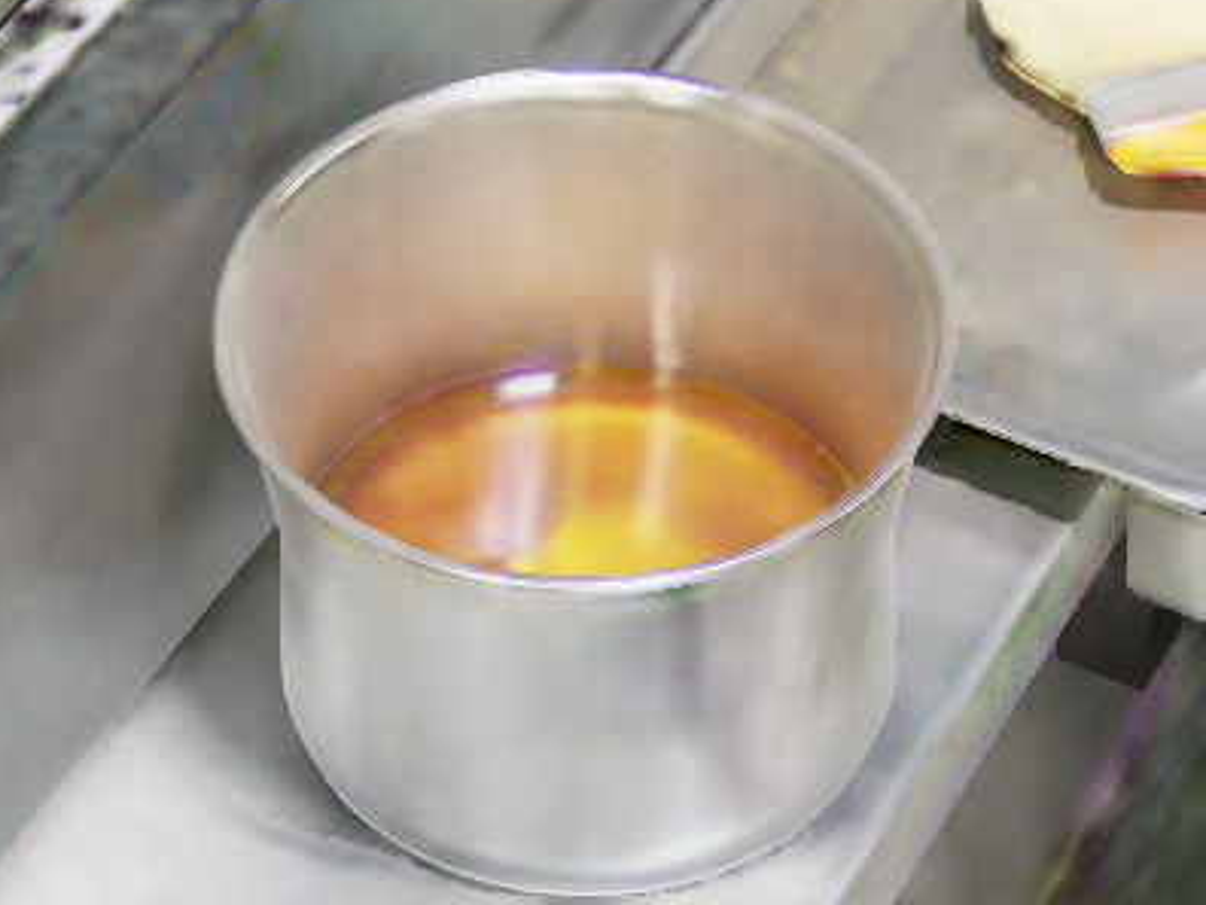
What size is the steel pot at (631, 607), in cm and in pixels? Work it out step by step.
Real size ≈ 16.2 cm
Edges: (528, 70), (704, 877)
Size in pixels = √((704 − 528)² + (877 − 70)²) = 826 px
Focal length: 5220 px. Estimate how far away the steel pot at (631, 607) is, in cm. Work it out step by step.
Depth = focal length × real size / size in pixels = 5220 × 16.2 / 826 = 102.4 cm
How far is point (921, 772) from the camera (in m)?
1.028
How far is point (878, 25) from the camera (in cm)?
118.0
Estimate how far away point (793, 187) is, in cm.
102.1
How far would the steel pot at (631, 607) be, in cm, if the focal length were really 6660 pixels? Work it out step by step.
Depth = focal length × real size / size in pixels = 6660 × 16.2 / 826 = 130.6 cm
